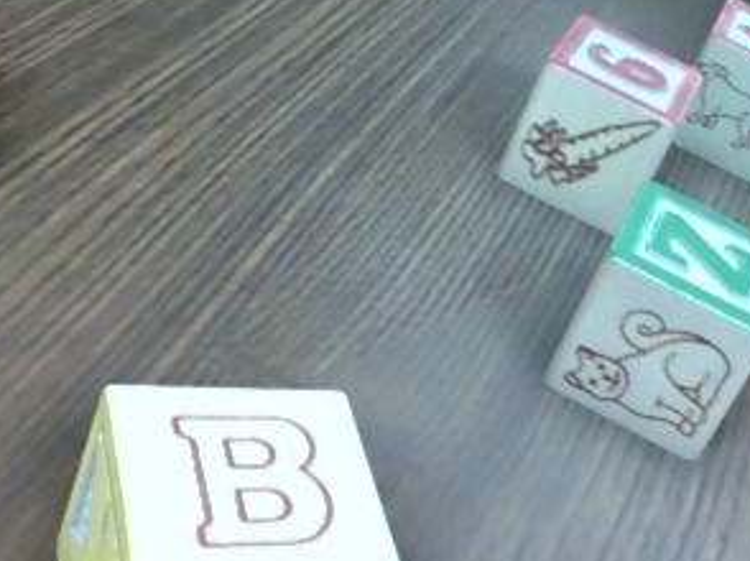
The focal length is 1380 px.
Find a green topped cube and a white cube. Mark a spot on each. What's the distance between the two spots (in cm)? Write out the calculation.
Green topped cube: pixel (677, 309), depth ≈ 22.4 cm
White cube: pixel (289, 544), depth ≈ 15.2 cm
Gap in the image plane ≈ 5.5 cm
Depth gap = 22.4 − 15.2 = 7.2 cm
Straight-line distance = √(gap in the image plane² + depth gap²) = √(5.5² + 7.2²) = 9.1 cm
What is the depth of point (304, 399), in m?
0.17
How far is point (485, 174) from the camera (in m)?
0.29
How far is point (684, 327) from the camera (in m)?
0.23
